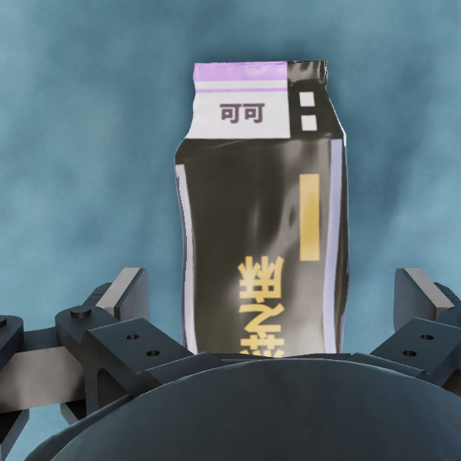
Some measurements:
Is the pointing axis of your fingers within 30mm of pixel (392, 330)? Return a boolean.
false

Find how much pixel (154, 76) is above or below the end effector axis, per the wrist camera. I need it in millimeters.
up 71mm

Which way is pixel (154, 76) from the gripper, left or right?
left

Is pixel (15, 17) right of the gripper or left of it?
left

